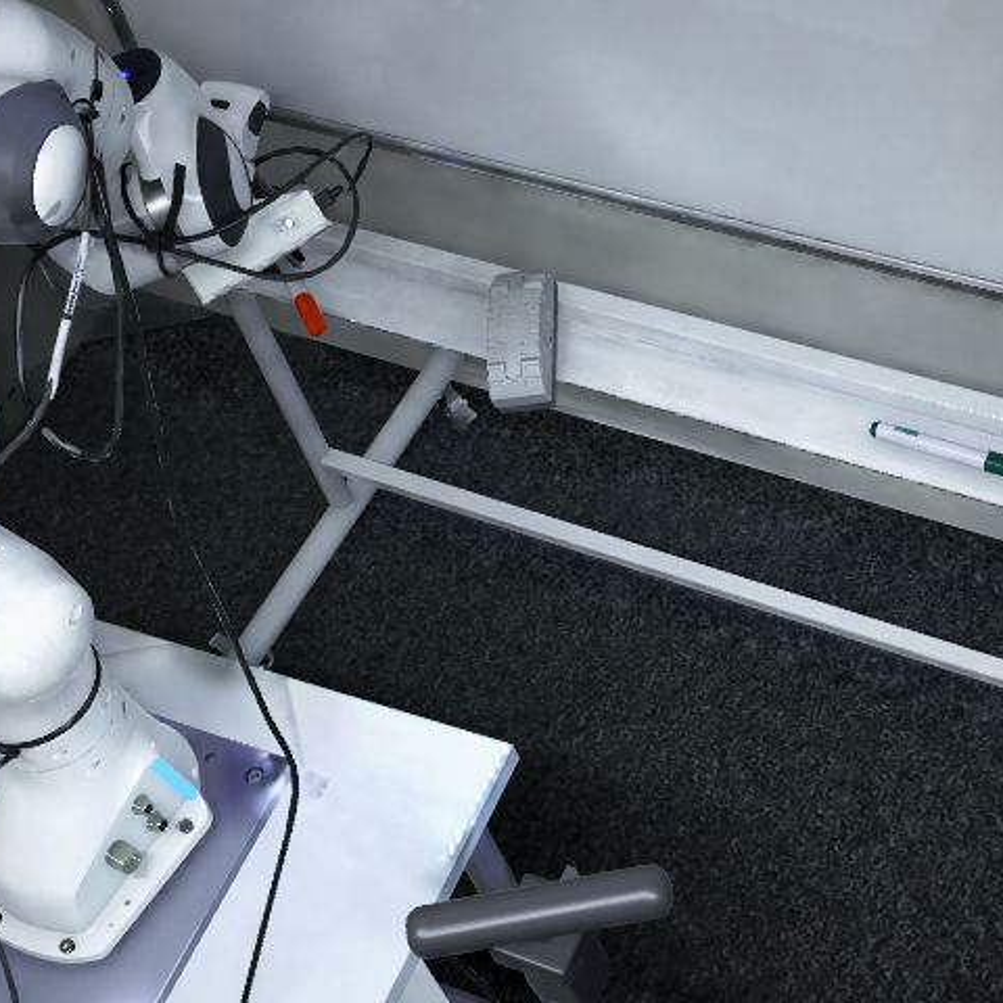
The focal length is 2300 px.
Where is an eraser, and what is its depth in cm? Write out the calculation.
Pixel: (519, 360)
Edges: (522, 271), (522, 411)
Size in the image = 411 - 271 = 140 px
True size: about 13.7 cm
Depth = focal length * true size / size in the image = 2300 * 13.7 / 140 = 225.1 cm
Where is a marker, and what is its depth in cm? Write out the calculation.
Pixel: (976, 456)
Edges: (871, 428), (984, 461)
Size in the image = sqrt((984 - 871)^2 + (461 - 428)^2) = 118 px
True size: about 10.7 cm
Depth = focal length * true size / size in the image = 2300 * 10.7 / 118 = 208.6 cm
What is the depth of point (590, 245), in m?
2.683
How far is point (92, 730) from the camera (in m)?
1.798
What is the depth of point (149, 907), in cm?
189.0
